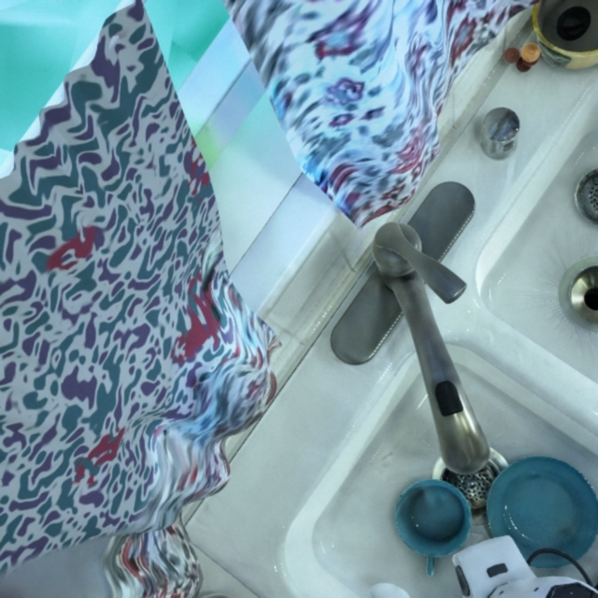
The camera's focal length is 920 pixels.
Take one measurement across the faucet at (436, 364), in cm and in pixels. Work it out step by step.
True span ≈ 23.3 cm
Edges: (405, 270), (472, 473)
Apparent span = √((472 - 405)² + (473 - 270)²) = 214 px
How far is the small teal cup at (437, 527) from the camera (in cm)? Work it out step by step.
True span ≈ 10.1 cm
Edges: (402, 492), (458, 548)
Apparent span = √((458 - 402)² + (548 - 492)²) = 79 px
Depth = focal length × true span / apparent span = 920 × 10.1 / 79 = 117.6 cm
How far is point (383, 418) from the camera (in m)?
1.25
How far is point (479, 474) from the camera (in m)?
1.29
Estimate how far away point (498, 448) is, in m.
1.28
